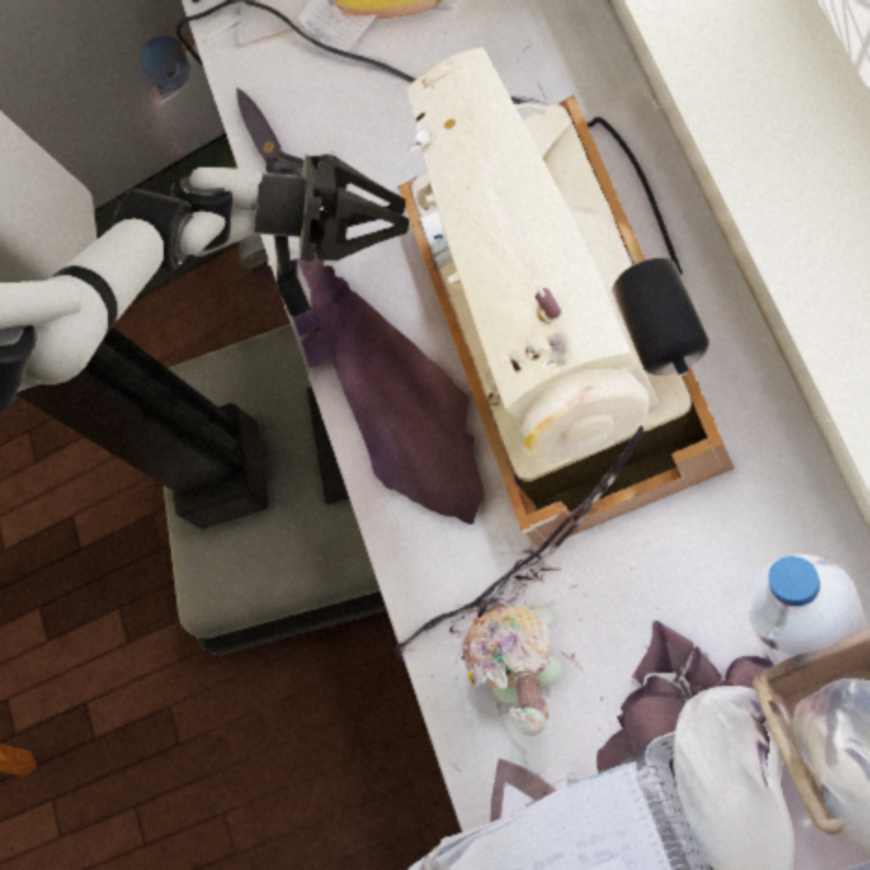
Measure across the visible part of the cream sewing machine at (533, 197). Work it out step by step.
True size ≈ 38.0 cm
Endpoints: (477, 48), (624, 440)
Apparent size = sqrt((624 - 477)^2 + (440 - 48)^2) = 419 px
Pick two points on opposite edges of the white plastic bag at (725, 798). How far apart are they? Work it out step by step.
True size ≈ 8.3 cm
Endpoints: (682, 804), (782, 791)
Apparent size = sqrt((782 - 682)^2 + (804 - 791)^2) = 101 px
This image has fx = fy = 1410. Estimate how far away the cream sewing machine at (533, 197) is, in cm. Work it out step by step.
Distance = focal length * true size / apparent size = 1410 * 38.0 / 419 = 127.9 cm
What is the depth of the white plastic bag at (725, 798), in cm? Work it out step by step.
Distance = focal length * true size / apparent size = 1410 * 8.3 / 101 = 115.9 cm
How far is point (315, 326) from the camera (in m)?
1.589
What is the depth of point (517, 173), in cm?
121.6
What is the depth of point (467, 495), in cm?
145.5
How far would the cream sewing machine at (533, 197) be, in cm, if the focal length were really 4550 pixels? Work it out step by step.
Distance = focal length * true size / apparent size = 4550 * 38.0 / 419 = 412.6 cm
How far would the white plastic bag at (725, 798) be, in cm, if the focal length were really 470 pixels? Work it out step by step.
Distance = focal length * true size / apparent size = 470 * 8.3 / 101 = 38.6 cm
